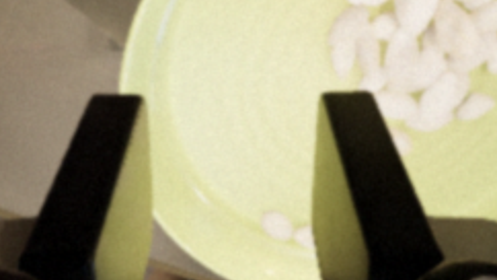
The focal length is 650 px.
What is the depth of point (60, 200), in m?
0.062
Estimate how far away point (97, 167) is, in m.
0.068
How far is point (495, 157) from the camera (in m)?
0.253
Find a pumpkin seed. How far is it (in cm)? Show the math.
Location: (395, 73)
Opposite edges: (387, 82), (409, 39)
Span in the image = √((409 - 387)² + (82 - 39)²) = 48 px
Real span ≈ 1.7 cm
Distance = focal length × real span / span in the image = 650 × 1.7 / 48 = 23.0 cm
